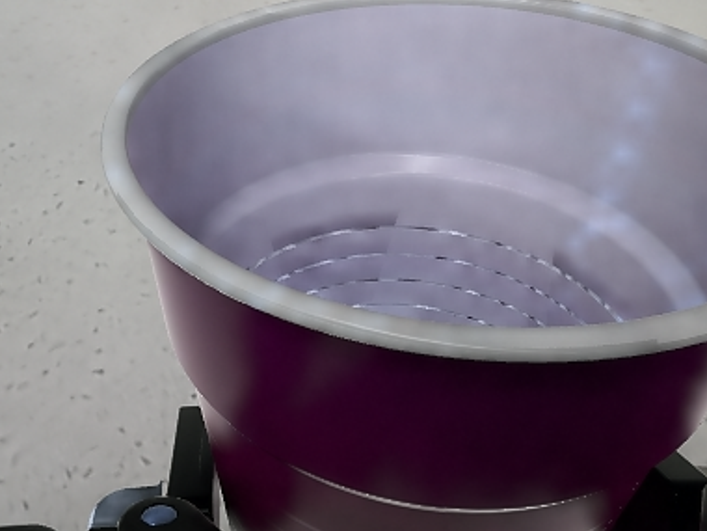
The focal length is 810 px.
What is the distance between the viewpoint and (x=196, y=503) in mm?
119

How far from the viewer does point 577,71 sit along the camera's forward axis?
0.142m

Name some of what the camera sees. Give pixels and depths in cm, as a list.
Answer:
- purple plastic cup [506,319]: 16.8 cm

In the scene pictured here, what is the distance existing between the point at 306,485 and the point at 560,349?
0.044 metres

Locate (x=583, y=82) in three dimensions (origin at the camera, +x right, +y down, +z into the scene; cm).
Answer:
(3.8, -3.1, 14.2)

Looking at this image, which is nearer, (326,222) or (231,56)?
(231,56)

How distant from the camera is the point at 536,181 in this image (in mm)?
154

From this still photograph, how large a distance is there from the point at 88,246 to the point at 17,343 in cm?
4.3

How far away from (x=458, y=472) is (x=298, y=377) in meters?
0.020

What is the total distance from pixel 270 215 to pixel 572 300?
57 millimetres

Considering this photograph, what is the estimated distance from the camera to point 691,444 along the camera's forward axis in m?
0.242

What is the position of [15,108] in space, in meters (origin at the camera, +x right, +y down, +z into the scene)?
(-0.135, -0.063, 0.306)

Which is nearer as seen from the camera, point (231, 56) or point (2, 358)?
point (231, 56)

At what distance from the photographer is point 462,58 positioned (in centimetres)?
14.8

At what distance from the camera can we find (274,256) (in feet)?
0.509

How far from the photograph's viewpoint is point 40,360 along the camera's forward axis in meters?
0.237

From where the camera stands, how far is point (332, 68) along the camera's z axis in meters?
0.145

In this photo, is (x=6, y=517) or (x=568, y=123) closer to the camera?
(x=568, y=123)
